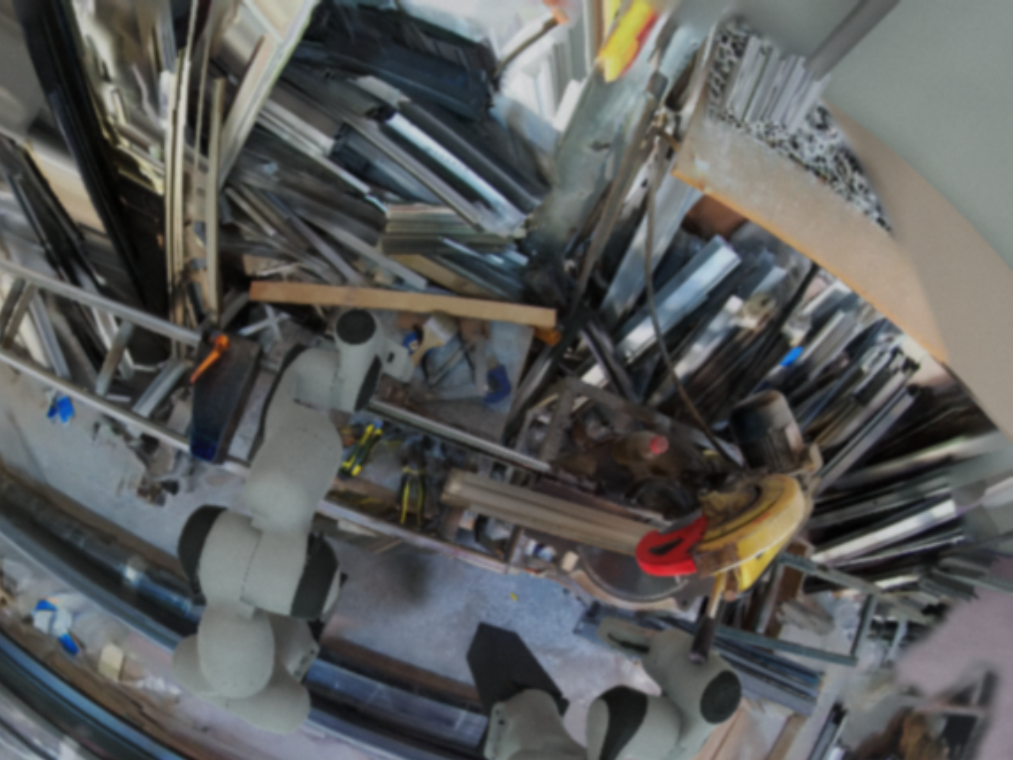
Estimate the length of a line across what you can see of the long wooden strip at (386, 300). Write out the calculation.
Physical size ≈ 74.0 cm
Edge pixels: (251, 289), (554, 315)
Size in the image = √((554 - 251)² + (315 - 289)²) = 304 px
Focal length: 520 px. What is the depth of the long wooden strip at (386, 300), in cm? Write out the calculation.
Distance = focal length × physical size / size in the image = 520 × 74.0 / 304 = 126.6 cm
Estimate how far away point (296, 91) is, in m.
1.005
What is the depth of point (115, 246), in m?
0.948
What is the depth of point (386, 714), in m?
1.589
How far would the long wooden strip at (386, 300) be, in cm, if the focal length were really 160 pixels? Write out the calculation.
Distance = focal length × physical size / size in the image = 160 × 74.0 / 304 = 38.9 cm
